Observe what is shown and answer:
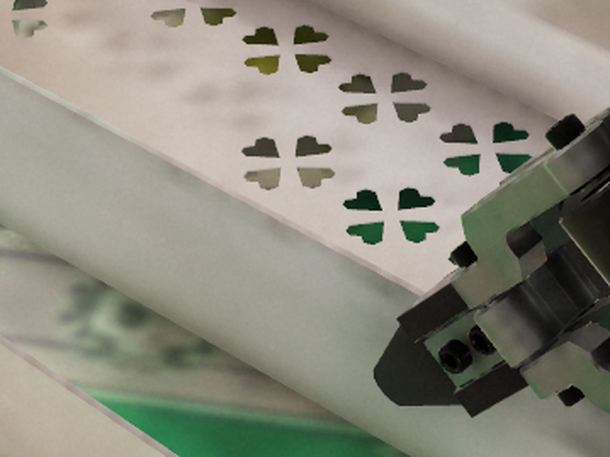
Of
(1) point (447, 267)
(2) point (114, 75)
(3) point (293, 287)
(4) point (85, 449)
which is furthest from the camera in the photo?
(2) point (114, 75)

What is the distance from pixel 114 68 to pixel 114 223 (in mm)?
70

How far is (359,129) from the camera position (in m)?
0.651

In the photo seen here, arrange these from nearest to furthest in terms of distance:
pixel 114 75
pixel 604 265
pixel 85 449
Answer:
pixel 604 265 < pixel 85 449 < pixel 114 75

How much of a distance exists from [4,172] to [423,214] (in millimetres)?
81

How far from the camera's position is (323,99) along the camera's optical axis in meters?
0.660

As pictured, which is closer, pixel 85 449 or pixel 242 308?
pixel 85 449

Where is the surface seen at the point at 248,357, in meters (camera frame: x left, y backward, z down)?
(0.010, -0.599, 0.024)

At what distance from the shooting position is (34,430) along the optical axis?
1.792 ft

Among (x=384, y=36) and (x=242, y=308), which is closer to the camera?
(x=242, y=308)

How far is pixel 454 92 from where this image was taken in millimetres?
661

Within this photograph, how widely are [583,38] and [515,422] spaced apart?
11.3 cm

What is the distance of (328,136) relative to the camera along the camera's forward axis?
64.9 cm

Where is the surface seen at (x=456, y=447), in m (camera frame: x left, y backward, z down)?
(-0.026, -0.569, 0.038)

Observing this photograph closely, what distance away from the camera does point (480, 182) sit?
0.637 m

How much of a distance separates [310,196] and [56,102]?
2.38 inches

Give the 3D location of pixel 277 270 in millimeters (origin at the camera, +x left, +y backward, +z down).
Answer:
(5, -578, 7)

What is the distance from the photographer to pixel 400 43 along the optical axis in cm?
67.5

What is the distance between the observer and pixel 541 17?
645 mm

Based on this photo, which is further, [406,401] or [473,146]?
[473,146]

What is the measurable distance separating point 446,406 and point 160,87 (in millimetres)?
127

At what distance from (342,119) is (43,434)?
0.436 feet

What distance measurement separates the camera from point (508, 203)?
1.523 ft
